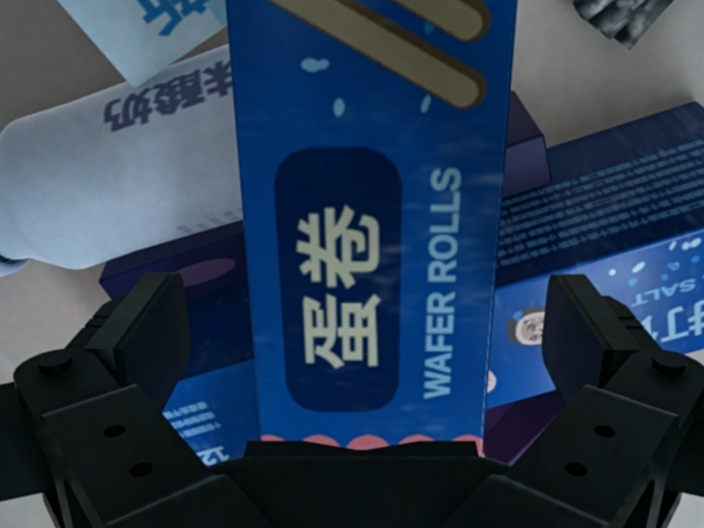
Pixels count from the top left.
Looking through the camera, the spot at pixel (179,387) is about 7.9 inches away.
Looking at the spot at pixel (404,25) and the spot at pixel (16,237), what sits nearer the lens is the spot at pixel (404,25).
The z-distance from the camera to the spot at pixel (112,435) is 3.3 inches.
